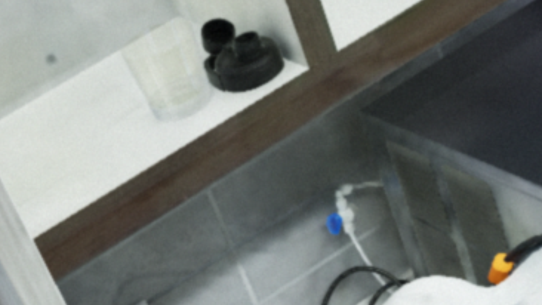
Q: Figure out the length of the clear container at (x=157, y=71). No need to be exact. Answer in a sentence.
A: My estimate is 0.1 m.
Q: i wonder if the clear container at (x=157, y=71) is wider than 0.16 m
A: No
